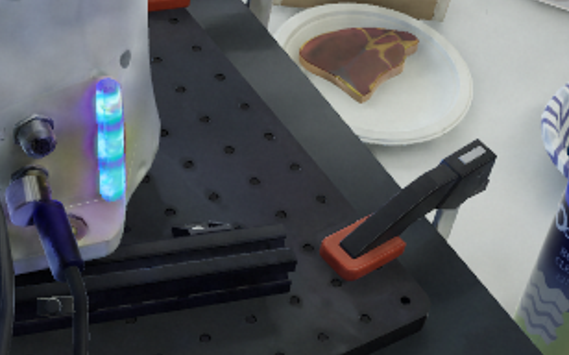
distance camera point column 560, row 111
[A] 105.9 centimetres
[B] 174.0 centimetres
A
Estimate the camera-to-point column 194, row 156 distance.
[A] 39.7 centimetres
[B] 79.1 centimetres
B
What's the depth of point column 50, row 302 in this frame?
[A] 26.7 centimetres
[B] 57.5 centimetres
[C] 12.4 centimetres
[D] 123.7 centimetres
B
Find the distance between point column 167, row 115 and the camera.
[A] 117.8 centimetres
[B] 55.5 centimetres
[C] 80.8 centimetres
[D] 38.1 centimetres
C
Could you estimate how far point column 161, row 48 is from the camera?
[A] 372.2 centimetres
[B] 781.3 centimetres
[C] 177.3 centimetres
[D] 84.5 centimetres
D
